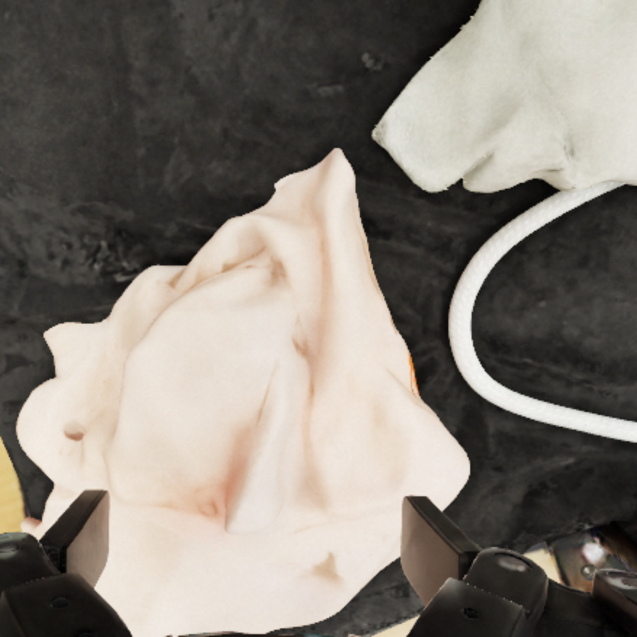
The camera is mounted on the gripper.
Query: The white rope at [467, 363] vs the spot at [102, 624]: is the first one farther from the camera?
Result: Yes.
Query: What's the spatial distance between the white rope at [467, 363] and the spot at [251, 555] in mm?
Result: About 166 millimeters.
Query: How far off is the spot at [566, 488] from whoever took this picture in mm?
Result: About 335 millimeters.
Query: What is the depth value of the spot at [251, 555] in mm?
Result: About 268 millimeters.
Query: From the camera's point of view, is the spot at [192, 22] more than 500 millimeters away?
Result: No.
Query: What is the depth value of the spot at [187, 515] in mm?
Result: About 251 millimeters.
